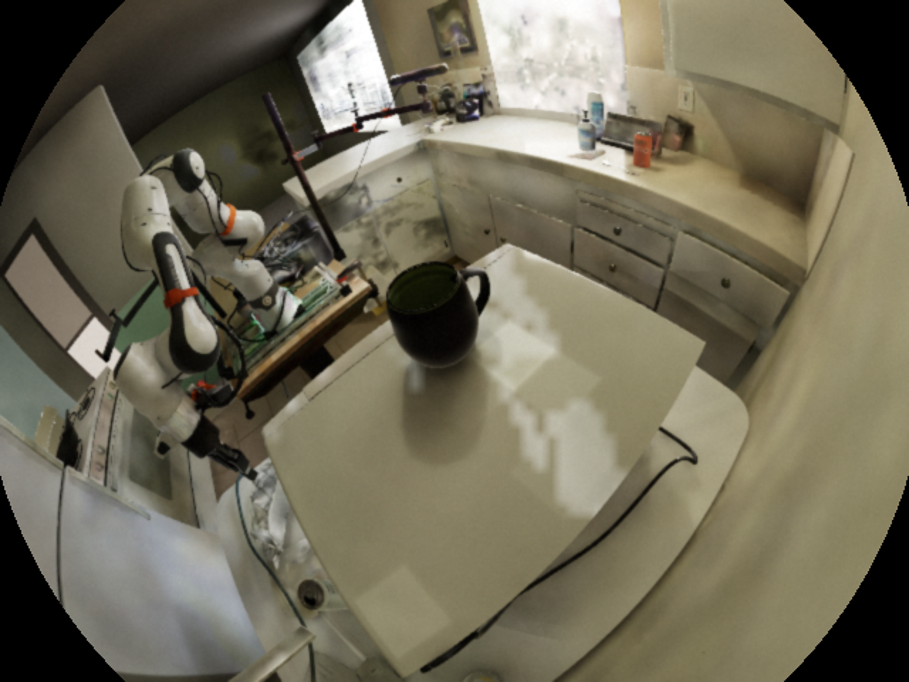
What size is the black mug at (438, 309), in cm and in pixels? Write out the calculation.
Actual size ≈ 12.6 cm
Opposite edges: (438, 261), (438, 367)
Apparent size = 367 - 261 = 106 px
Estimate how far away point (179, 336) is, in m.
0.38
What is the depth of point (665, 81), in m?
0.84
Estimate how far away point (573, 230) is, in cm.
123.6
